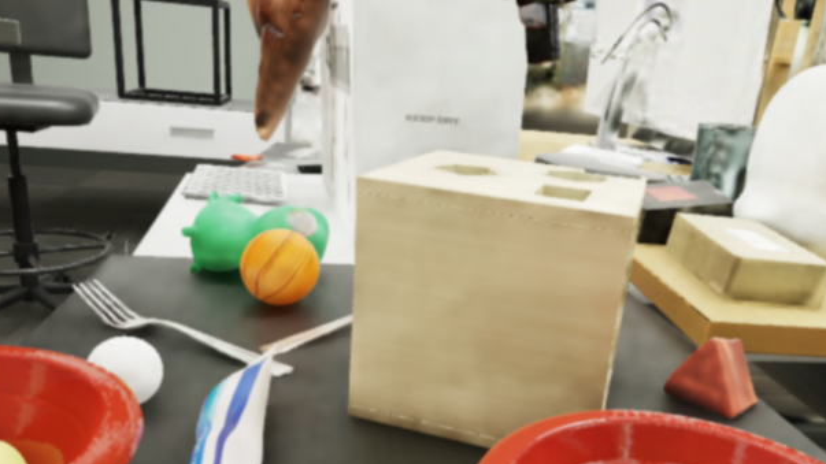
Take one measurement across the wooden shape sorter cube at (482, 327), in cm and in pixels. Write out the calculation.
Physical span ~ 17.6 cm
Endpoints: (468, 443), (504, 158)
Span in the image = sqrt((504 - 468)**2 + (443 - 158)**2) = 287 px
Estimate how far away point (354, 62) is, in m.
1.018
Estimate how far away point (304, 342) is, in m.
0.498
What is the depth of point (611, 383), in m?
0.487
